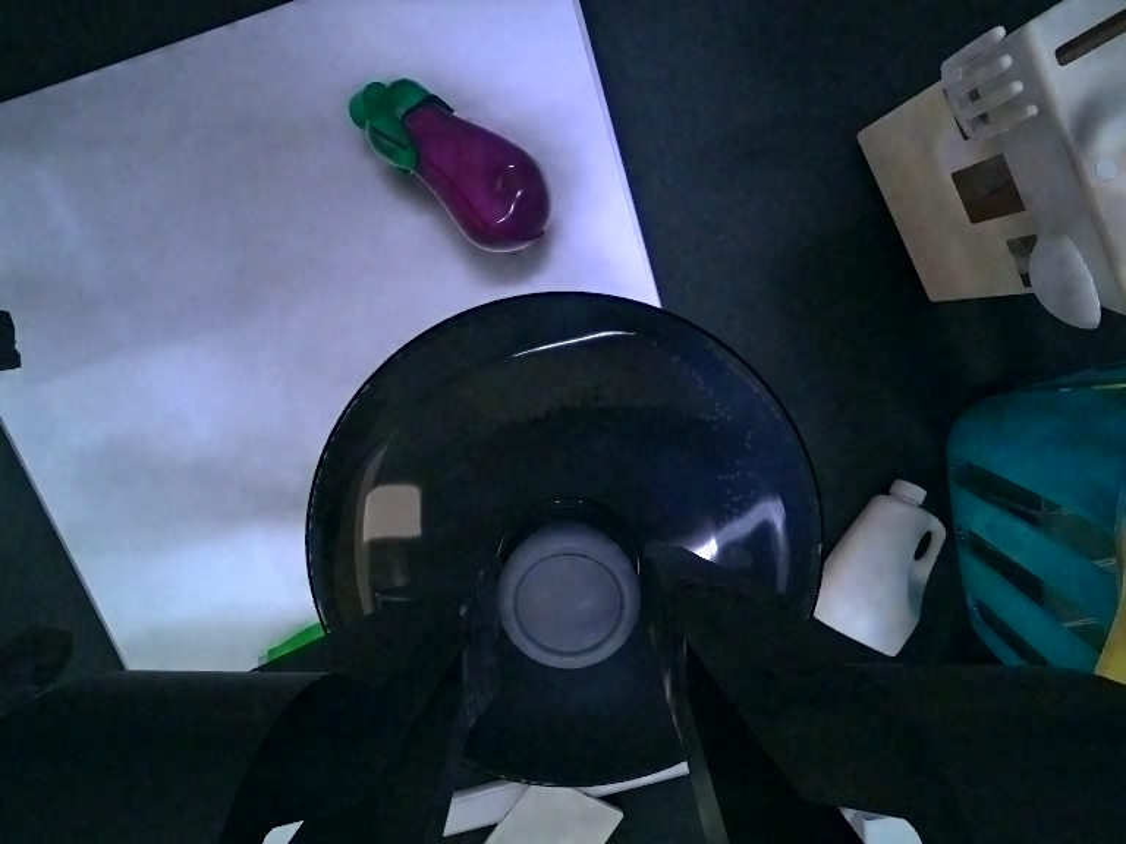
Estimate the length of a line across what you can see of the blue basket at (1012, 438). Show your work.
Real span ≈ 10.7 cm
Edge pixels: (1035, 384), (1035, 649)
Span in the image = 649 − 384 = 265 px
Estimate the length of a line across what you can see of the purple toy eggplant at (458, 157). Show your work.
Real span ≈ 7.4 cm
Edge pixels: (378, 82), (540, 235)
Span in the image = √((540 − 378)² + (235 − 82)²) = 223 px
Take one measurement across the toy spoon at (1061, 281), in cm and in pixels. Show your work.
Real span ≈ 2.6 cm
Edge pixels: (1036, 242), (1093, 328)
Span in the image = √((1093 − 1036)² + (328 − 242)²) = 103 px
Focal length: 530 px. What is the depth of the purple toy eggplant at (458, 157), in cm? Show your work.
Distance from the camera = focal length × real span / span in the image = 530 × 7.4 / 223 = 17.6 cm
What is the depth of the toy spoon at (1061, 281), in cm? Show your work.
Distance from the camera = focal length × real span / span in the image = 530 × 2.6 / 103 = 13.4 cm
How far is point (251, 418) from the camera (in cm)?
22.0
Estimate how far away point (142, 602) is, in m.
0.234
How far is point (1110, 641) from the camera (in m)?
0.116
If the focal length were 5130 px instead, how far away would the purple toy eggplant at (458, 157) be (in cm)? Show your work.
Distance from the camera = focal length × real span / span in the image = 5130 × 7.4 / 223 = 170.2 cm
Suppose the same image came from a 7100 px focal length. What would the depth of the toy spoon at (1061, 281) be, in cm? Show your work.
Distance from the camera = focal length × real span / span in the image = 7100 × 2.6 / 103 = 179.2 cm
